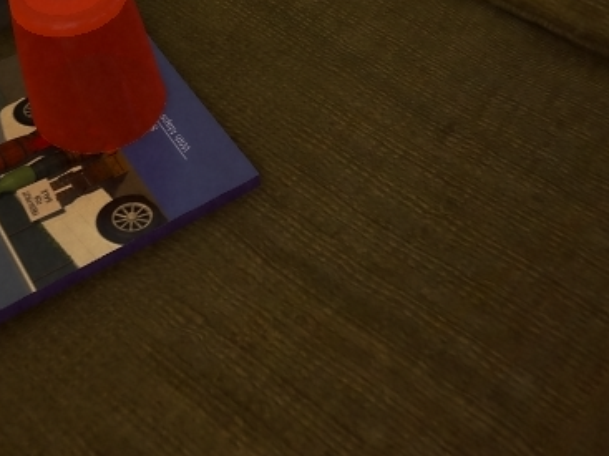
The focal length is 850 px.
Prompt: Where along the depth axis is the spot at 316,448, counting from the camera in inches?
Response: about 14.3 inches

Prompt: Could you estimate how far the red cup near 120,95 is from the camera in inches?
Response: about 16.7 inches

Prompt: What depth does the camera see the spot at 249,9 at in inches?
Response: about 20.4 inches

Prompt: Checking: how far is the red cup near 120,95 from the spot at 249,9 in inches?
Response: about 5.1 inches

